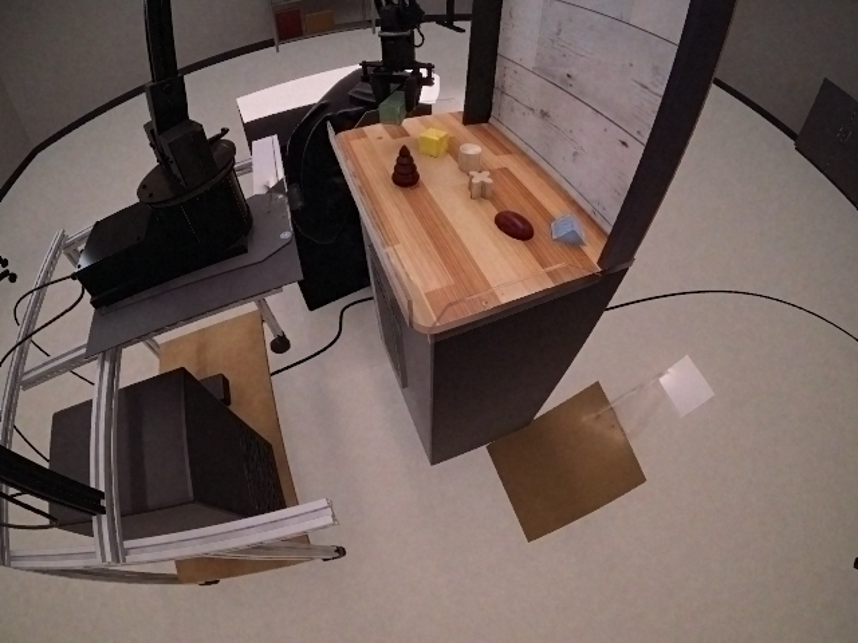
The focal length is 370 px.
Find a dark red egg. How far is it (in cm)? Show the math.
Pixel: (518, 223)
Edges: (495, 215), (533, 234)
Size in pixels = sqrt((533 - 495)^2 + (234 - 215)^2) = 42 px
Real size ≈ 4.6 cm
Distance from the camera = focal length * real size / size in pixels = 370 * 4.6 / 42 = 40.5 cm
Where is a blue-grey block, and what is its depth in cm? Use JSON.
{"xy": [559, 232], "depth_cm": 37.5}
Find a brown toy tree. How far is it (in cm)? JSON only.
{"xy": [406, 177], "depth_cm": 41.9}
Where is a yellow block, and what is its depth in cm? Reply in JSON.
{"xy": [439, 138], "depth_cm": 45.1}
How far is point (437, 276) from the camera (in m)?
0.35
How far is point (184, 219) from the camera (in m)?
0.28
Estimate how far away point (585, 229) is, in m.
0.39
